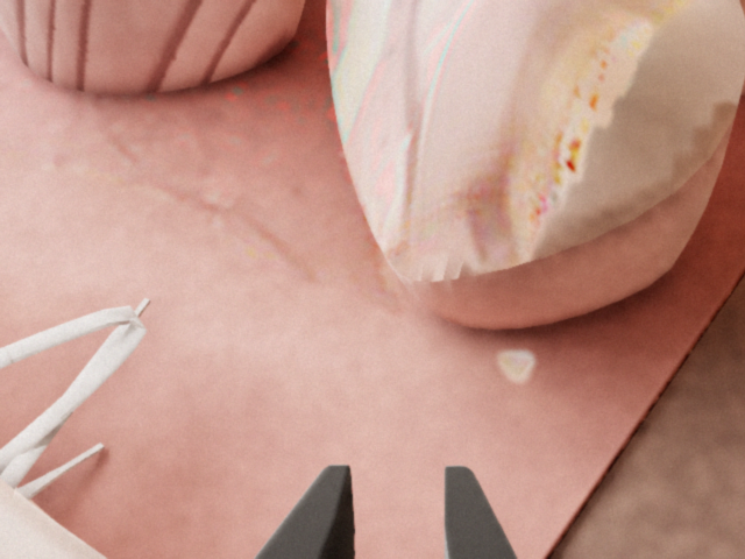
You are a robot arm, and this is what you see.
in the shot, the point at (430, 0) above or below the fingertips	above
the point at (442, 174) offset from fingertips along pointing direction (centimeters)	19.9
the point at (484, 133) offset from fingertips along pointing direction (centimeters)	18.4
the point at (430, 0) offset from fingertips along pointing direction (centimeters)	26.1
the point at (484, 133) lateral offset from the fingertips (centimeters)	right: 1.7
